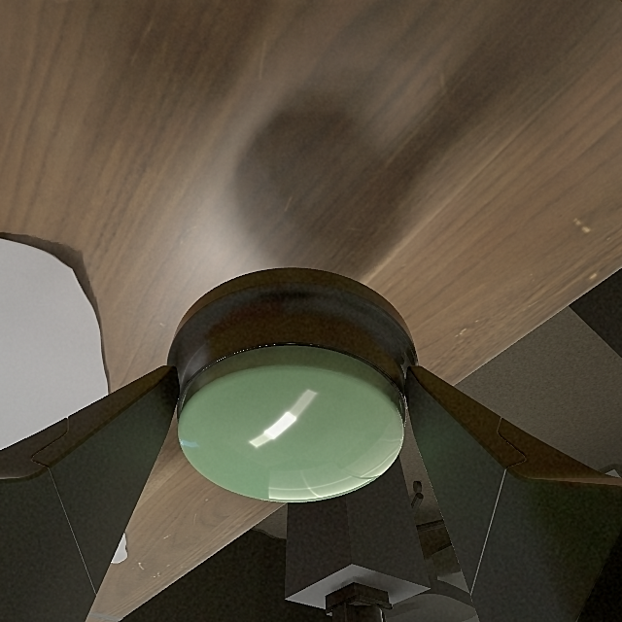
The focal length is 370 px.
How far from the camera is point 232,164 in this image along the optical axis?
173 millimetres

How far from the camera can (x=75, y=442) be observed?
0.074 meters

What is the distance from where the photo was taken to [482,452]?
0.241 feet

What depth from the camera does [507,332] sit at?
237 millimetres

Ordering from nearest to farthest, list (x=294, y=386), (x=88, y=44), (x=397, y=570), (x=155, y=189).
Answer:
(x=294, y=386)
(x=88, y=44)
(x=155, y=189)
(x=397, y=570)

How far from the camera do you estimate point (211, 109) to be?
0.160 metres

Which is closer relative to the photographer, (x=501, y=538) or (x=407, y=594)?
(x=501, y=538)

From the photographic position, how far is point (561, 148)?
0.565ft

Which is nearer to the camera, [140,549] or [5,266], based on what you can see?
[5,266]

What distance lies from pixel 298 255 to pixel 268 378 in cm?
11.7

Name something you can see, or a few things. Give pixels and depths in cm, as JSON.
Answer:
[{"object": "green button", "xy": [330, 368], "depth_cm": 9.5}]

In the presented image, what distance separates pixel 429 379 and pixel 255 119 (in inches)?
5.20

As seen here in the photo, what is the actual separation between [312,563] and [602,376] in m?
1.565

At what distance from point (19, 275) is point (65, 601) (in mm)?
187

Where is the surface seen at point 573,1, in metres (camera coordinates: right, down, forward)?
(0.100, -0.118, 0.142)

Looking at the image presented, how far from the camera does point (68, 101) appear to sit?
15.7cm

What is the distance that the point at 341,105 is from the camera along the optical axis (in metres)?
0.160

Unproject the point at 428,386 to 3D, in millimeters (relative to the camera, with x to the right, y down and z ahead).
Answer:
(31, 20, 100)
